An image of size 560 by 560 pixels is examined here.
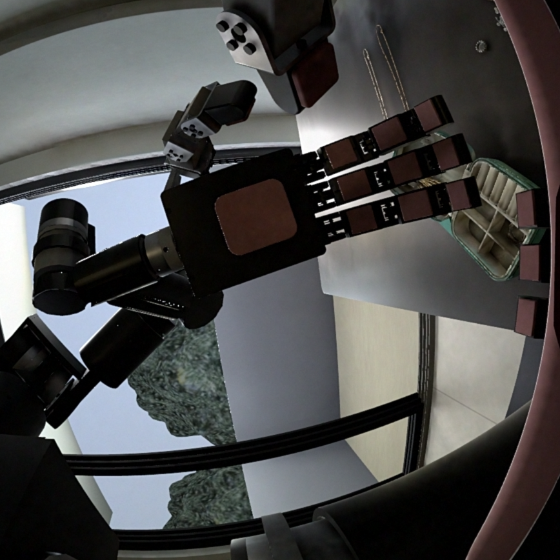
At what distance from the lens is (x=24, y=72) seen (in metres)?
0.402

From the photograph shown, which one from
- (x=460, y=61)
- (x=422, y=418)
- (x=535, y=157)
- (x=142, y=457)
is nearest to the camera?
(x=535, y=157)

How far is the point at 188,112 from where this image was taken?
0.575ft

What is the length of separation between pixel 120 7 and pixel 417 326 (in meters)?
1.751

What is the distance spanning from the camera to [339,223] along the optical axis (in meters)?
0.298

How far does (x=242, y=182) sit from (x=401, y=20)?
346 mm

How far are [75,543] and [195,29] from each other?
83.5 cm

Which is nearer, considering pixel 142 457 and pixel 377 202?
pixel 377 202

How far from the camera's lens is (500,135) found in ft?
0.737

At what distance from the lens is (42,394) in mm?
377

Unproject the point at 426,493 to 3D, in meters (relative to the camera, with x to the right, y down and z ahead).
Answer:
(0.092, 0.134, 0.142)

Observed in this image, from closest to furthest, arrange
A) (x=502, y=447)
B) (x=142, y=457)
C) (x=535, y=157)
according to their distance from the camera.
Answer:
(x=502, y=447), (x=535, y=157), (x=142, y=457)

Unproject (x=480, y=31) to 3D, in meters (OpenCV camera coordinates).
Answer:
(0.213, -0.257, 0.192)

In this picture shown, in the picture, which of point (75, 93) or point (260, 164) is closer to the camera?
point (260, 164)

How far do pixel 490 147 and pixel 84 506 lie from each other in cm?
55.0

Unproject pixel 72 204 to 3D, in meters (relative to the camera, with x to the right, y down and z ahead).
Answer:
(-0.257, -0.093, 0.307)

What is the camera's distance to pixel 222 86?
17.1cm

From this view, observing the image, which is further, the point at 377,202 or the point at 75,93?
the point at 75,93

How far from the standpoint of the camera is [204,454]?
1213 millimetres

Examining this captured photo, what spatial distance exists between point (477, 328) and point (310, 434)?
0.895 meters

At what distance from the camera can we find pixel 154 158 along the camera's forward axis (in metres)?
1.008

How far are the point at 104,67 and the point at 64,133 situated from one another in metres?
0.416

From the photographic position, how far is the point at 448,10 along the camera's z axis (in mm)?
215
